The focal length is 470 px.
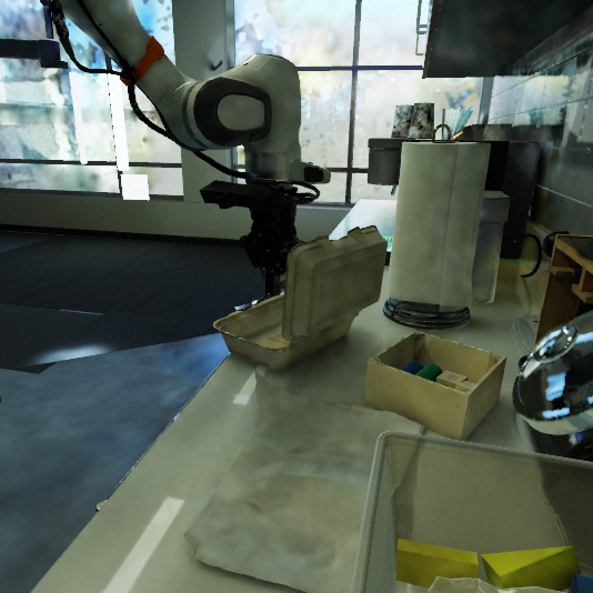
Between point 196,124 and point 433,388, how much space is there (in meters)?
0.451

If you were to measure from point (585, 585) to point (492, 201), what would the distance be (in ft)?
2.462

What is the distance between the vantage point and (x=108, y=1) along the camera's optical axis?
545 millimetres

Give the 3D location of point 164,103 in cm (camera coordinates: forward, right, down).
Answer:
(69.8, -19.5, -28.5)

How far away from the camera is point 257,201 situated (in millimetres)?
640

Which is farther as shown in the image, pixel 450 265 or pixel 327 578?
pixel 450 265

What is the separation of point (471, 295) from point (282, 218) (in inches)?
16.33

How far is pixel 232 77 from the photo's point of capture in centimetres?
63.4

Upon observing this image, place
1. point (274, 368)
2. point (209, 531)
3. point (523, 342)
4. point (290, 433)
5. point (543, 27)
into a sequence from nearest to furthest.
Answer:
point (209, 531), point (290, 433), point (274, 368), point (523, 342), point (543, 27)

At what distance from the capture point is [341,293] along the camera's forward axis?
2.248 ft

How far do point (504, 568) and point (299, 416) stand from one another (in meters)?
0.285

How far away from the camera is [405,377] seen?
0.569m

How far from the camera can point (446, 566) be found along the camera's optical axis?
352 mm

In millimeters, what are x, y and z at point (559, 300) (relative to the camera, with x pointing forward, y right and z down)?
(705, 389, 6)

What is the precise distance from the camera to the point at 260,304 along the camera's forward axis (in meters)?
0.837

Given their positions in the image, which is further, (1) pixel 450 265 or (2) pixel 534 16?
(2) pixel 534 16

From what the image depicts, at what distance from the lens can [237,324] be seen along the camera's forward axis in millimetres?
787

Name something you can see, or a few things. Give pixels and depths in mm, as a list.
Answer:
- beige takeout container (314, 282): 618 mm
- white paper towel roll (434, 201): 795 mm
